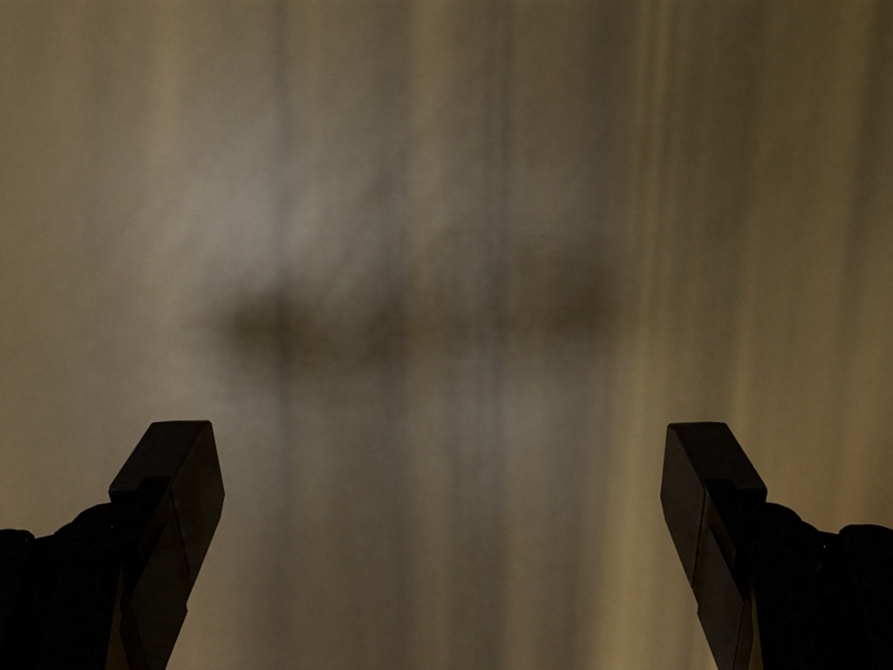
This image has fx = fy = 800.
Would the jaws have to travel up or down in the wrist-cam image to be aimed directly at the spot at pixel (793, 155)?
Up.

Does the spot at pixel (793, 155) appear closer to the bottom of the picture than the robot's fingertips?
No.

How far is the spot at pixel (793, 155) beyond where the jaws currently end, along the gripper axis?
0.091 m.

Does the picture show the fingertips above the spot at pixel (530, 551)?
Yes.

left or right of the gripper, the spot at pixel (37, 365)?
Left.

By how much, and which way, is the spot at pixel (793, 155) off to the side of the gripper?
Right 0.086 m.

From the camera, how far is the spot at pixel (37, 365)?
0.193 m.

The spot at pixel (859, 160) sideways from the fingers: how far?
Right 0.103 m.

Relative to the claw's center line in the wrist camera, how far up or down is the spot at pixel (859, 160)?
Up 0.026 m.

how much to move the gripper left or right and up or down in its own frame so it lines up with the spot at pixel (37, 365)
Left 0.098 m and down 0.018 m.

